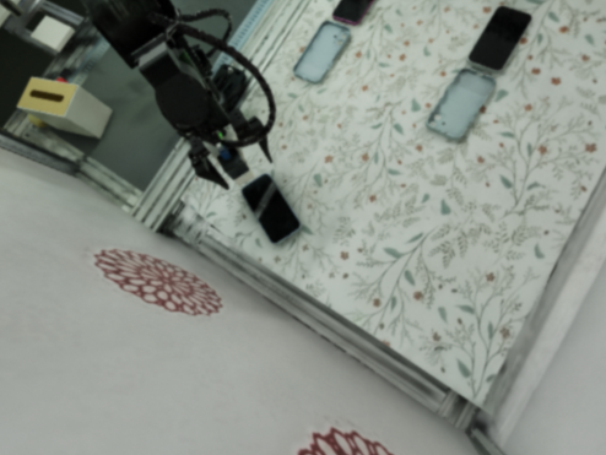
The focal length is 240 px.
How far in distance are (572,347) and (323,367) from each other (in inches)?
15.08

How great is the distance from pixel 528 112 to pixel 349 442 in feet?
2.067

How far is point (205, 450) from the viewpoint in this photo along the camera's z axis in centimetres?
13.8

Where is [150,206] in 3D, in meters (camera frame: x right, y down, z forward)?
(-0.353, -0.041, 0.576)

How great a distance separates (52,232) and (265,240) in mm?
303

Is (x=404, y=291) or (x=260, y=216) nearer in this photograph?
(x=404, y=291)

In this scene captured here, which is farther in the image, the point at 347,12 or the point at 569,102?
the point at 347,12

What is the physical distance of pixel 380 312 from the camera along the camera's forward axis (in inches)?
16.78

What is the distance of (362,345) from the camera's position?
43.6 centimetres

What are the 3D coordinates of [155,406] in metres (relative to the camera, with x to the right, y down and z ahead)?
(-0.094, 0.116, 0.149)

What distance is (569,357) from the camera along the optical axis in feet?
1.110

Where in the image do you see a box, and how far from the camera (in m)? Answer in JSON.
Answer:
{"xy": [88, 114], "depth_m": 0.615}

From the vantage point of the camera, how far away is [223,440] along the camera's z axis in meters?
0.151

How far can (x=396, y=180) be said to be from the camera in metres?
0.482

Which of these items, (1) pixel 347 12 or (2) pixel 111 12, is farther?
(1) pixel 347 12

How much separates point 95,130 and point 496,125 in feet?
2.973

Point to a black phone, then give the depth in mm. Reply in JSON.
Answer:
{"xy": [353, 12], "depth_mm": 589}

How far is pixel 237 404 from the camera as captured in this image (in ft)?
0.622

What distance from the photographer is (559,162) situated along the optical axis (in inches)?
17.14
